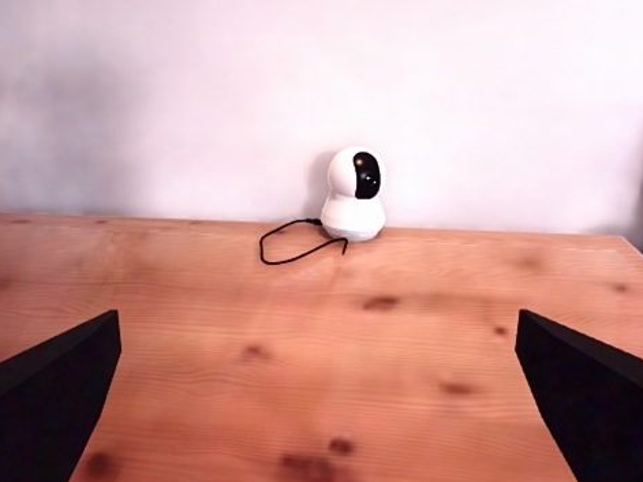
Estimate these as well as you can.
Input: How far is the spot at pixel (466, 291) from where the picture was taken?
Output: 0.561 meters.
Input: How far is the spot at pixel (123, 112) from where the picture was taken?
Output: 0.743 meters.
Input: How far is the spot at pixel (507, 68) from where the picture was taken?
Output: 0.672 meters.
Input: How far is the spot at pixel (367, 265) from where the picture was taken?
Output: 0.620 meters.
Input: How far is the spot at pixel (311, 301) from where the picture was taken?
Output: 0.539 meters.
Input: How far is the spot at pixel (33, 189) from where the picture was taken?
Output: 0.803 meters.
